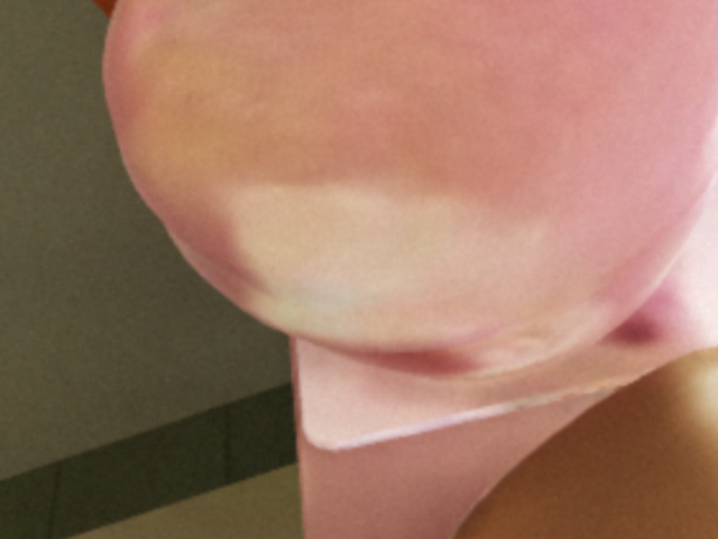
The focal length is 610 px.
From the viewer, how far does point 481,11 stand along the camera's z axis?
77 mm

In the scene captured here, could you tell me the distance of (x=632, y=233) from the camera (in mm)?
75

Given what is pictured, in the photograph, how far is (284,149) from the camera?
8.0cm

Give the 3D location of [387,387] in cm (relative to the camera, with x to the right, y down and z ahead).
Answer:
(0.7, 2.4, 12.5)

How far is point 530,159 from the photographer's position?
0.223 feet

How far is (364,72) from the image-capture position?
3.14 inches

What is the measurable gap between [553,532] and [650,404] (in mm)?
16

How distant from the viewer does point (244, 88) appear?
88mm

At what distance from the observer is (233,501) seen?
477 millimetres

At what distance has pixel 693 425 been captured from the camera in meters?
0.049

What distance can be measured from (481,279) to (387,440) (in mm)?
57

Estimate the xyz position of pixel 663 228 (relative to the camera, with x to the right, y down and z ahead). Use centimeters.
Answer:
(4.2, -0.6, 7.7)

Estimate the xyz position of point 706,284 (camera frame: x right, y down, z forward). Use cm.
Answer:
(6.7, 0.3, 10.5)

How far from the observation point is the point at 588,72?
0.068 meters
